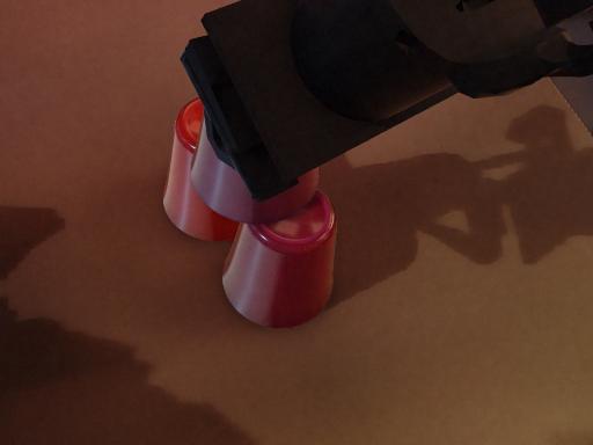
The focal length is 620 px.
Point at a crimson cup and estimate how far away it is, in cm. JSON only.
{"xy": [284, 277], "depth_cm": 36.5}
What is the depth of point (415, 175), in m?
0.495
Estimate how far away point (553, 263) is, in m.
0.465
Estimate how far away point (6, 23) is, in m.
0.529
